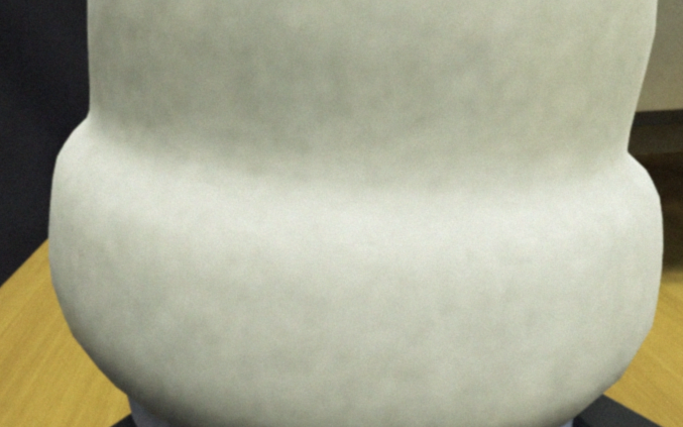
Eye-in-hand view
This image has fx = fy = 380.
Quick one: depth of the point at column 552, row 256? ~3.6 cm
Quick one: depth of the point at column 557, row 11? ~3.5 cm
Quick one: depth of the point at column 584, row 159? ~4.2 cm
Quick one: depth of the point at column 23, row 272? ~32.3 cm
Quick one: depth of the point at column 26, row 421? ~20.1 cm
